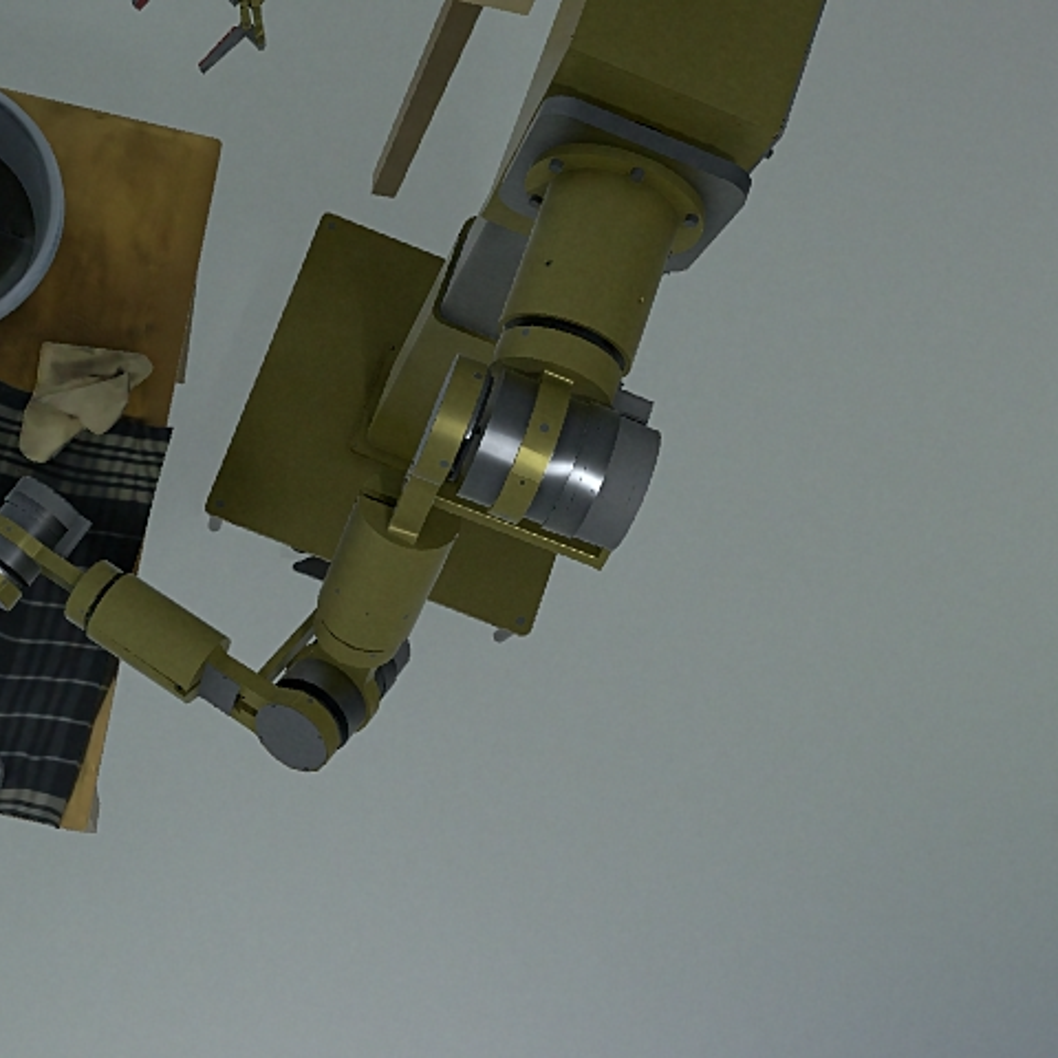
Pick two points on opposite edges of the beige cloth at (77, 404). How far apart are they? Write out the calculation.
Physical size ≈ 10.3 cm
Edges: (33, 393), (120, 416)
Apparent size = √((120 - 33)² + (416 - 393)²) = 90 px
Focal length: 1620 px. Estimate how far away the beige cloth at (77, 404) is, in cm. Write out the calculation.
Distance = focal length · physical size / apparent size = 1620 · 10.3 / 90 = 185.4 cm
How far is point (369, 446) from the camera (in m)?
2.341
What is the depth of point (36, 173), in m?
1.803
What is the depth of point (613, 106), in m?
1.182
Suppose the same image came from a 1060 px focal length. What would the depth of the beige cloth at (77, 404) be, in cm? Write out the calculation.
Distance = focal length · physical size / apparent size = 1060 · 10.3 / 90 = 121.3 cm
